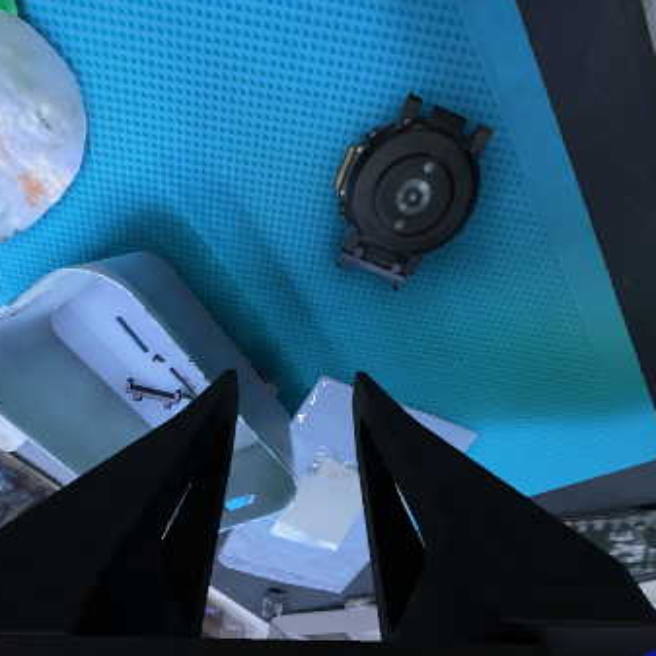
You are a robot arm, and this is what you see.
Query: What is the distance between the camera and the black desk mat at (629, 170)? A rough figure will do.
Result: 13 cm.
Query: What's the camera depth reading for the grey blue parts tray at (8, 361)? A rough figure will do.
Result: 13 cm.
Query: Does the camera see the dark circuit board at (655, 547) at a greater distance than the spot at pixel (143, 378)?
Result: Yes.
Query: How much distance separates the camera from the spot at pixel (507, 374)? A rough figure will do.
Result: 18 cm.
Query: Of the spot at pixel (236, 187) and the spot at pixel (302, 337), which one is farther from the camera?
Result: The spot at pixel (302, 337).
